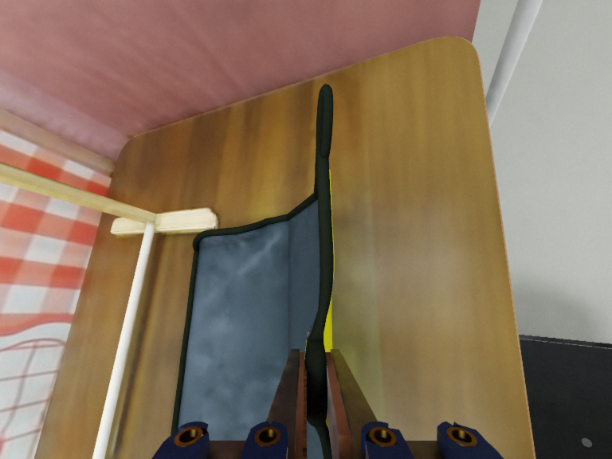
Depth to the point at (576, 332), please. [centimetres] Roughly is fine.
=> ~69cm
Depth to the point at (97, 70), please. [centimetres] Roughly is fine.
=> ~35cm
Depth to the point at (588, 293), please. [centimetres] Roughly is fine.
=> ~70cm
